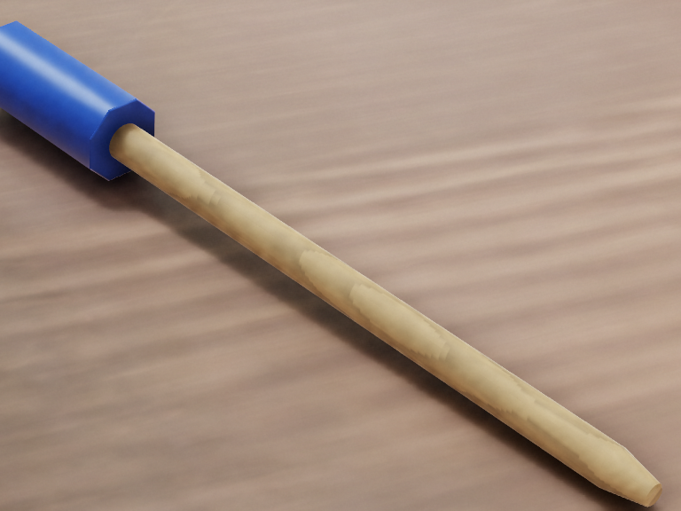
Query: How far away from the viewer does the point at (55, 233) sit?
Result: 346 mm
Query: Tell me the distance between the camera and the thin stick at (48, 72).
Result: 360 mm
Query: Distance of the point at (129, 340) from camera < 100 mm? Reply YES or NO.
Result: NO
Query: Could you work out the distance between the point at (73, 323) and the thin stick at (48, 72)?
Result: 57 mm
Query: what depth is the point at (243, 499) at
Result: 292 mm
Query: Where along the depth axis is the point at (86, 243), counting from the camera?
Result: 344 mm
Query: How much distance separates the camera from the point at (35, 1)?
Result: 416 mm
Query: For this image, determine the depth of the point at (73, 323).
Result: 325 mm
